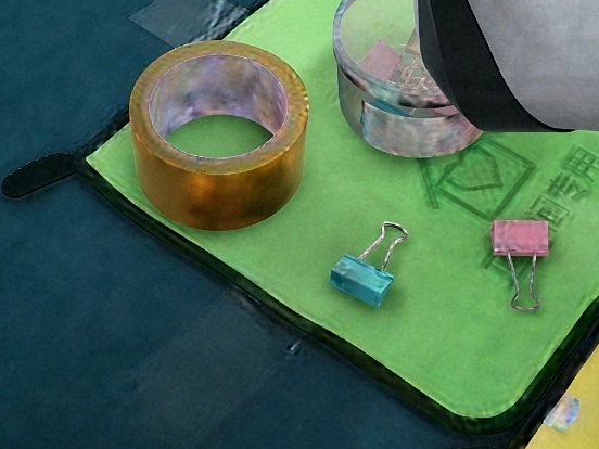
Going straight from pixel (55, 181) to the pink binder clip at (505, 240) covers 26.5 centimeters.
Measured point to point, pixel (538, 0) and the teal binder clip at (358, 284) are 31.6 centimeters apart.
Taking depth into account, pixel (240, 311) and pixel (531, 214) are 18.2 centimeters apart.
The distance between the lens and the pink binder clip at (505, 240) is 70.4 centimeters.
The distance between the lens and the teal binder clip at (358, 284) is 67.9 centimeters.
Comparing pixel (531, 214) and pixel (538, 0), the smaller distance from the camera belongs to pixel (538, 0).
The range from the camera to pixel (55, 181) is 73.3 centimeters.
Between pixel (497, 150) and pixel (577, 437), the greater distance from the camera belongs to pixel (497, 150).
